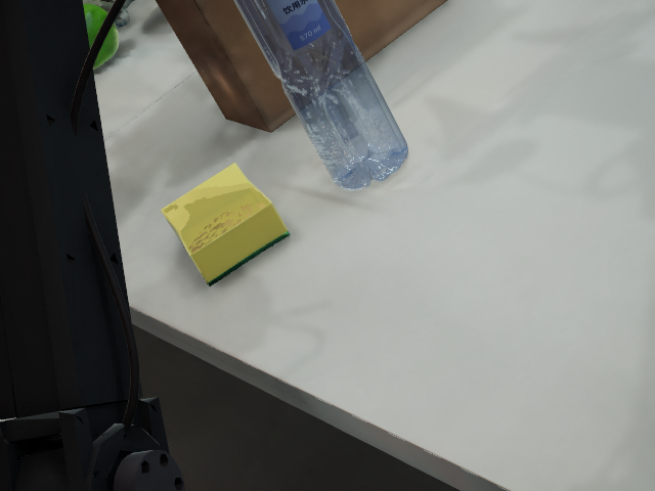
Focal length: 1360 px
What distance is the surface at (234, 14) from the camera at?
Around 110.6cm.

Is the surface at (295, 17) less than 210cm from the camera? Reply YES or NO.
YES.

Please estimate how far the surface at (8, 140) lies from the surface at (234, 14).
Around 55.1cm.

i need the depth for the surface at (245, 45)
Around 111.5cm.

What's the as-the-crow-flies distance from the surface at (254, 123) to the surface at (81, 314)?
Around 60.6cm.

